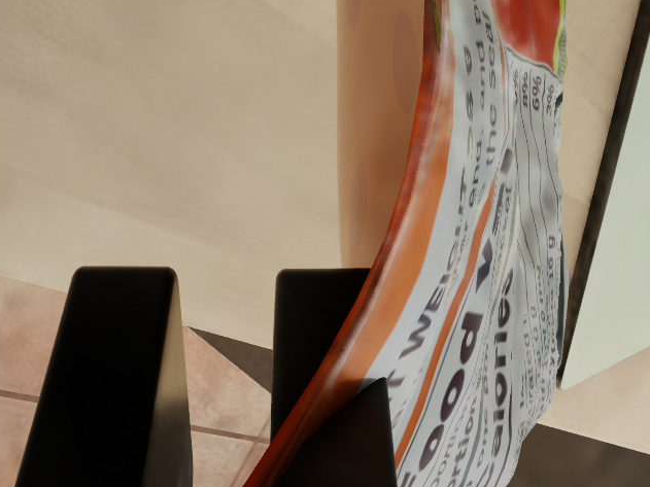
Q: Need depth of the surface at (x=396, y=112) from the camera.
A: 0.085 m
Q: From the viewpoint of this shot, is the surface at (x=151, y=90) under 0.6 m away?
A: Yes
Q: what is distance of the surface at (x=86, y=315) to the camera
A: 0.082 m
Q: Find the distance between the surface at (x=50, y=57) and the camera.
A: 0.294 m
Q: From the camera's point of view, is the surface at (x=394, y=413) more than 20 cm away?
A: No
